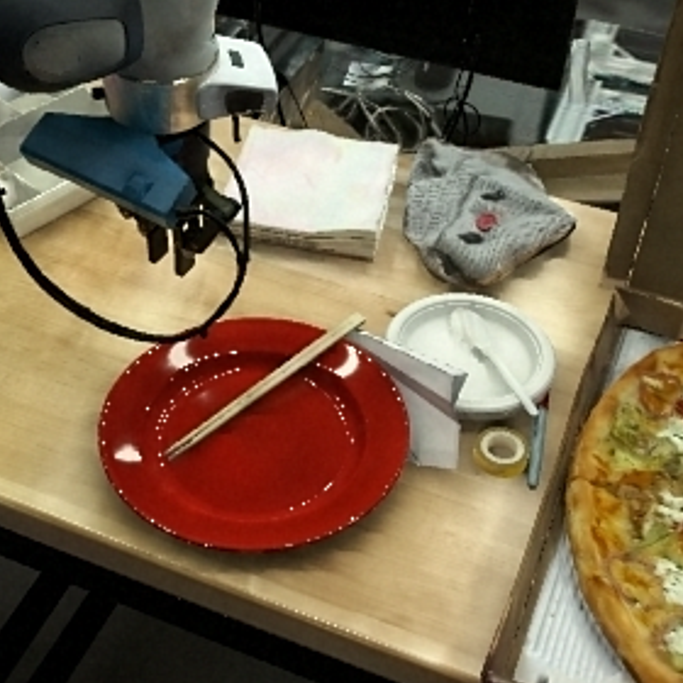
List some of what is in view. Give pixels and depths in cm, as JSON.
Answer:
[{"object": "wooden chopsticks", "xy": [340, 335], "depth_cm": 102.5}, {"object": "red plate", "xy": [262, 467], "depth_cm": 94.3}]

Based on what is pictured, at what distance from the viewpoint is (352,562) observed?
885 mm

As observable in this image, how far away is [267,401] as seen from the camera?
99.7 cm

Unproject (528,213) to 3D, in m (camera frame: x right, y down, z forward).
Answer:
(0.191, -0.132, 1.169)

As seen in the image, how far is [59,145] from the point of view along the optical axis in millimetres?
830

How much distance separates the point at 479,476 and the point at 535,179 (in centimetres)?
39.5

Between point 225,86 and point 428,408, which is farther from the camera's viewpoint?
point 428,408

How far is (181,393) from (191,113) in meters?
0.270

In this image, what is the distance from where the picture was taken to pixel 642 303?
1.057 m

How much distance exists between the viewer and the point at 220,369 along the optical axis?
1.020 meters

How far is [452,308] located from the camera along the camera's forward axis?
1.073 metres

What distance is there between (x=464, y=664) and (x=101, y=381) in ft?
1.337

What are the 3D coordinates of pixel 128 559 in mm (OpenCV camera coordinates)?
(-169, 172, 893)

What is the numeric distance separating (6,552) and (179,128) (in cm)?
41.9

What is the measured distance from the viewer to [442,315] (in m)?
1.072

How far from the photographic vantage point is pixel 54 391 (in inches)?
39.40
